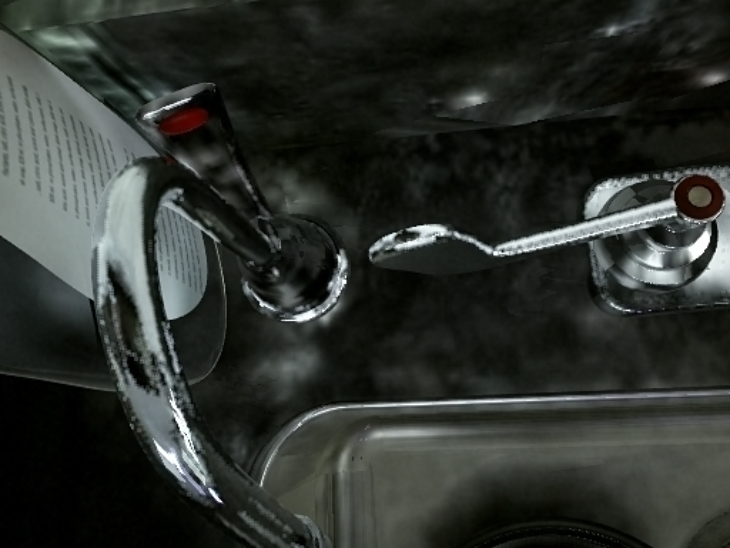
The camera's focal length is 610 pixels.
Of the tap handle @ (408,244) and the point at (682,116), the camera is closer to the tap handle @ (408,244).
The small faucet @ (227,194) and the point at (228,231) sit about 35 mm from each other.
The distance between the camera and the small faucet @ (227,194) comes out to 207 mm.
From the viewpoint of this photo, the point at (228,231) is 176 mm away.
In camera coordinates, the point at (519,381) has a depth of 245 mm.
Along the camera's viewing axis, the point at (603,137) is 260 mm out.
The point at (173,49) appears at a camera distance of 202 mm.
